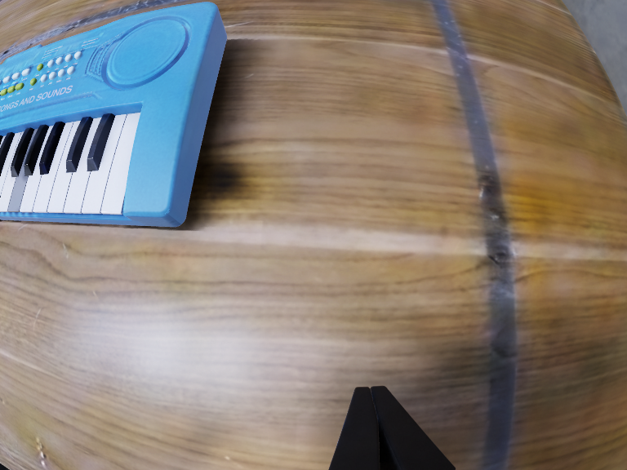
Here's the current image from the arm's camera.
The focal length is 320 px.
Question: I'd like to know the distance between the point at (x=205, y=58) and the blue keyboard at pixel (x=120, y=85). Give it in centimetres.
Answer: 5.9 cm

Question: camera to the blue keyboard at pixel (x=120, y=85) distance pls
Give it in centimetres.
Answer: 16.9 cm

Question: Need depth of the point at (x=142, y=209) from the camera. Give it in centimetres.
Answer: 15.7 cm

